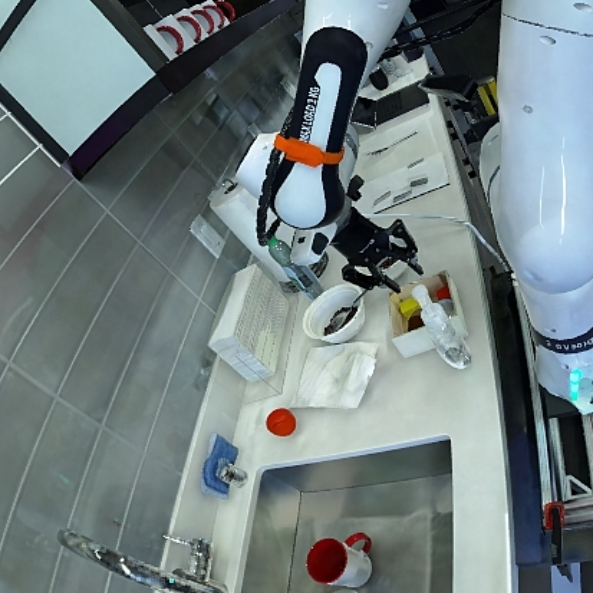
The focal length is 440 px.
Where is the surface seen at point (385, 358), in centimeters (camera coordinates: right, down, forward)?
(17.7, 12.2, 86.4)

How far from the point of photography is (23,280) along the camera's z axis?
2.242 feet

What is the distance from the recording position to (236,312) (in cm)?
98.9

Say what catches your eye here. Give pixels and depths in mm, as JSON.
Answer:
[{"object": "white board", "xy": [401, 183], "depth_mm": 1284}, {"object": "faucet", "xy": [148, 579], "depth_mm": 408}, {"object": "clear holder", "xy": [254, 369], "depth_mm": 928}, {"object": "crumpled white paper towel", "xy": [345, 363], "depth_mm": 889}]

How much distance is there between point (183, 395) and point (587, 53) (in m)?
0.895

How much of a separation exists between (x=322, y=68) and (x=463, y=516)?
0.605m

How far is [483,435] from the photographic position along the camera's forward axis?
626 millimetres

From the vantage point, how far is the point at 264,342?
104.2cm

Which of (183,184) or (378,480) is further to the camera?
(183,184)

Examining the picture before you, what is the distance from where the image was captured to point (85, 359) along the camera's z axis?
743mm

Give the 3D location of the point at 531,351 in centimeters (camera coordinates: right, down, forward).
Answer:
(39.8, 8.4, 67.5)

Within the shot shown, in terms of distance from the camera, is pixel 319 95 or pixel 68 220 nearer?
pixel 319 95

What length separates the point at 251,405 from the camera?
101.0cm

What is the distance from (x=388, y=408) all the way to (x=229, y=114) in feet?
3.778

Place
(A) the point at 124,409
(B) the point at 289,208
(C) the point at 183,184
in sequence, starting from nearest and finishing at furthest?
(B) the point at 289,208, (A) the point at 124,409, (C) the point at 183,184

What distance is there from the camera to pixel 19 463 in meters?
0.567

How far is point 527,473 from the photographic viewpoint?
1.886 ft

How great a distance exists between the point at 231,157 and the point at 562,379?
1.165m
